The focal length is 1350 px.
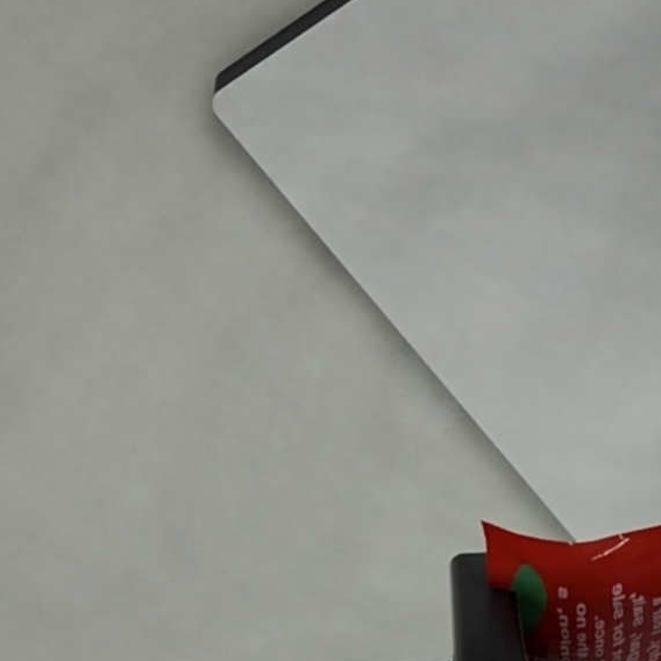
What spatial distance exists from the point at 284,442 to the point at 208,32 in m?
0.081

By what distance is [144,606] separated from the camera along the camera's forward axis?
0.287 metres

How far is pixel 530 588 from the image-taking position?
0.152m

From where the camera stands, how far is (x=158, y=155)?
0.225 metres

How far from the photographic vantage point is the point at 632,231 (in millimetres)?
222

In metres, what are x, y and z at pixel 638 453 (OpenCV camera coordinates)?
(0.058, 0.023, 0.249)

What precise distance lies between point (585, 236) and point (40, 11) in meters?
0.091

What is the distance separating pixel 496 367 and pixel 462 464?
30 millimetres

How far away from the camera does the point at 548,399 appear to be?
24.3 centimetres

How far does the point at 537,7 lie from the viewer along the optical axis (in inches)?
7.93

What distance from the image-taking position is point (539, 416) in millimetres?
245

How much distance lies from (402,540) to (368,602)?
0.064 feet

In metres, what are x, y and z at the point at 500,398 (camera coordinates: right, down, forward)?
(0.031, 0.012, 0.243)

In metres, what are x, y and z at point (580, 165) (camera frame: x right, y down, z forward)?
(0.039, -0.026, 0.216)

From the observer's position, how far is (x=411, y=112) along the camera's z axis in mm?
212

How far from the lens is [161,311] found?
24.2cm
